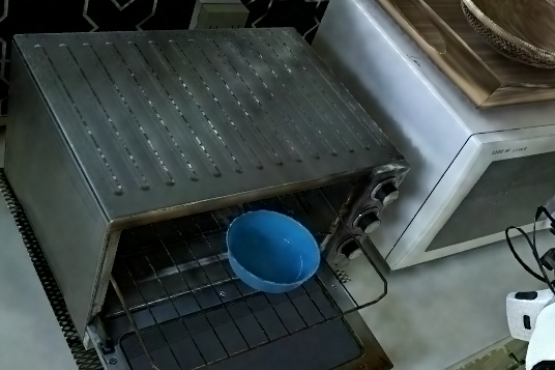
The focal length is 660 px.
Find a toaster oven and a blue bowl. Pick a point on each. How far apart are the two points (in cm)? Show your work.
Toaster oven: at (81, 198), depth ≈ 68.4 cm
Blue bowl: at (278, 238), depth ≈ 83.6 cm
Difference across the image ≈ 20.1 cm
Depth difference = 83.6 − 68.4 = 15.2 cm
Total distance = √(difference across the image² + depth difference²) = √(20.1² + 15.2²) = 25.2 cm
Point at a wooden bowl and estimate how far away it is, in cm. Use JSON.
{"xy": [538, 27], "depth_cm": 117.4}
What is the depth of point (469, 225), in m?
1.064
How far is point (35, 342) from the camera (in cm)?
79.1
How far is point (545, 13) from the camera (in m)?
1.181
